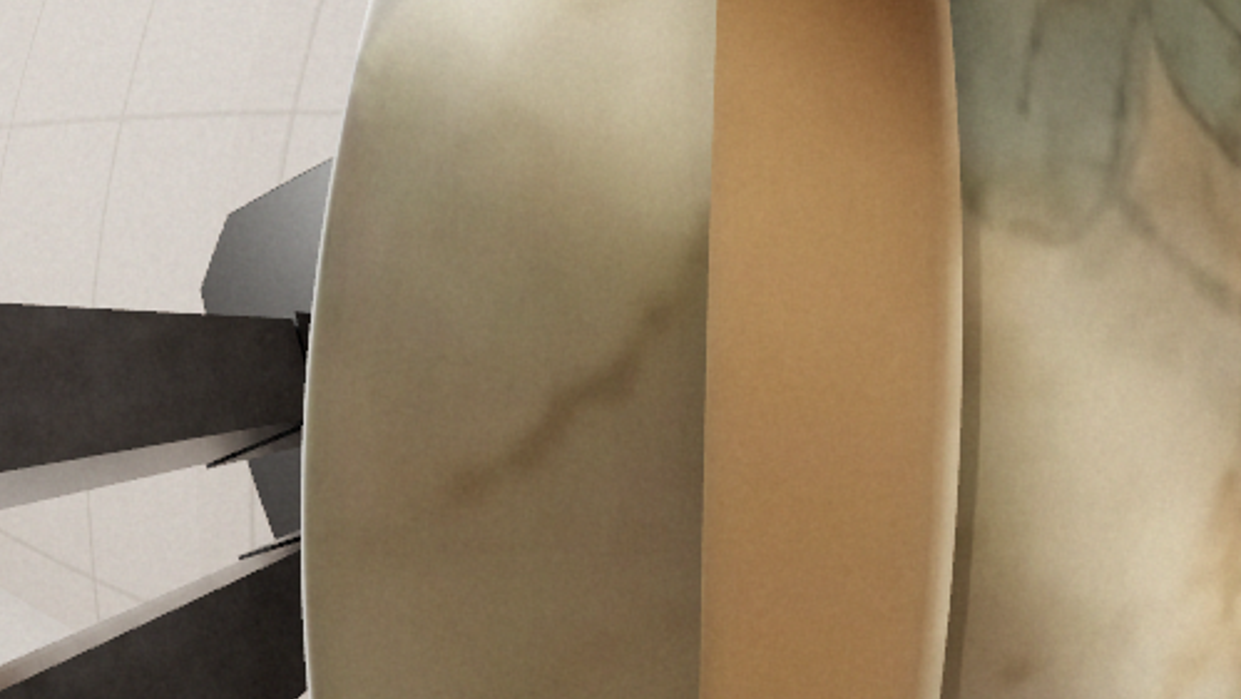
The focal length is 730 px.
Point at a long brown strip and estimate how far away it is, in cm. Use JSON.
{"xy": [866, 613], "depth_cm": 6.8}
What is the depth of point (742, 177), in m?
0.069
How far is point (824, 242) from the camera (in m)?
0.068
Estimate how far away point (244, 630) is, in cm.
18.5
